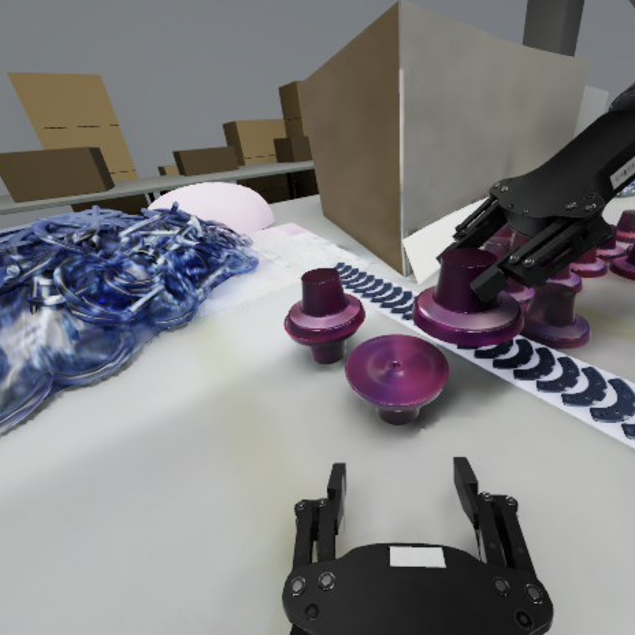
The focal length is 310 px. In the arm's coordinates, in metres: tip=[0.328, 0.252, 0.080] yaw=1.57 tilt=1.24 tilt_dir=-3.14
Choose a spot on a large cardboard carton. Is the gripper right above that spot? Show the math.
Large cardboard carton: pixel (412, 122)
Spot straight below the gripper: (400, 506)
Offset right in the image ~ 0.047 m
Offset up in the image ~ 0.326 m
Image right, in the arm's axes = (cos(yaw), sin(yaw)) = (cos(1.57), sin(1.57)) = (0.001, 1.000)
Image up, in the arm's axes = (-sin(yaw), cos(yaw)) = (-1.000, 0.001)
Move = offset right * image right + offset up * image up = 0.047 * (0.001, 1.000) + 0.326 * (-1.000, 0.001) = (-0.326, 0.047) m
Goal = tip + move = (0.328, 0.252) + (-0.326, 0.047) = (0.002, 0.299) m
Distance to move = sqrt((-0.326)**2 + 0.047**2) = 0.329 m
Lined up (within 0.02 m)? 0.329 >= 0.02, so no
